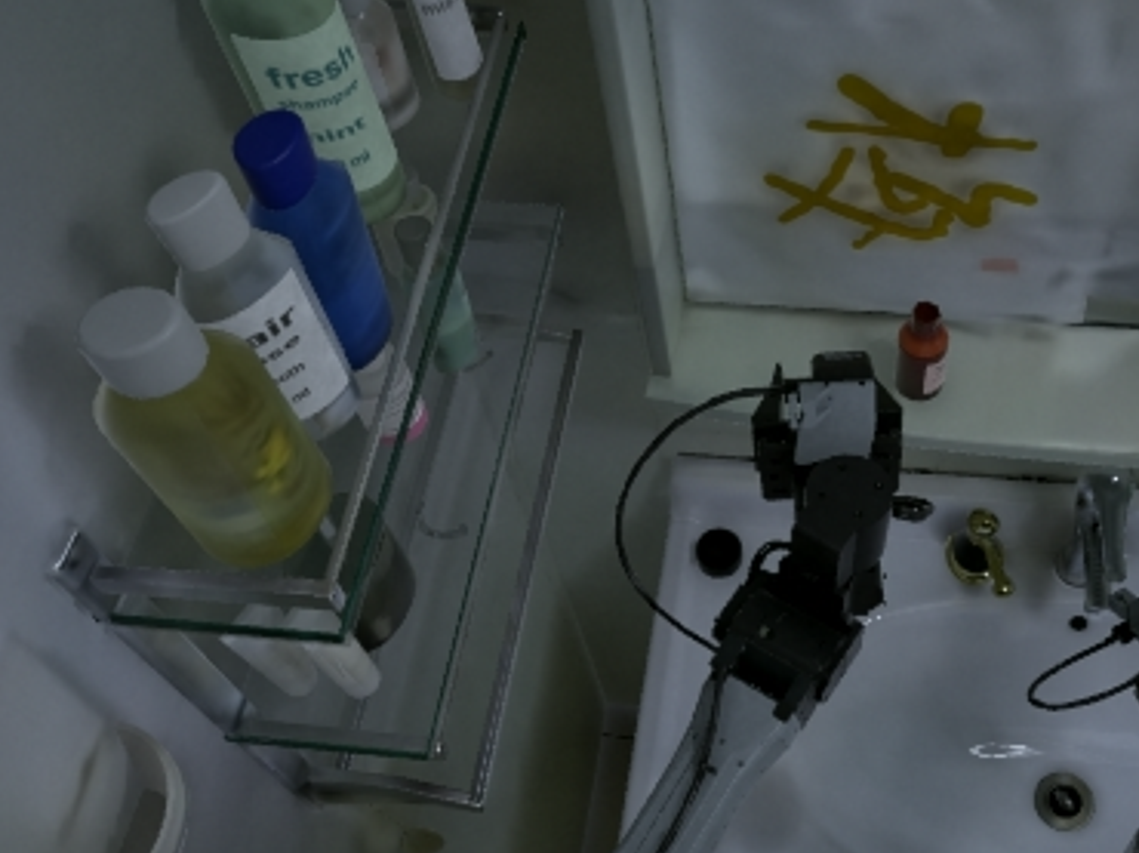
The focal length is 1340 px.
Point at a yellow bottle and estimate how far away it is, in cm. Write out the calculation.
Location: (253, 441)
Endpoints: (157, 493), (289, 405)
Apparent span = sqrt((289 - 157)^2 + (493 - 405)^2) = 159 px
Actual span ≈ 7.4 cm
Depth = focal length * actual span / apparent span = 1340 * 7.4 / 159 = 62.4 cm
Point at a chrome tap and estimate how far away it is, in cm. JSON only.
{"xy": [1091, 546], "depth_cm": 129.2}
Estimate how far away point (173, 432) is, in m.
0.614
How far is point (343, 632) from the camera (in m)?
0.688
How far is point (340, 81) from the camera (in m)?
0.751
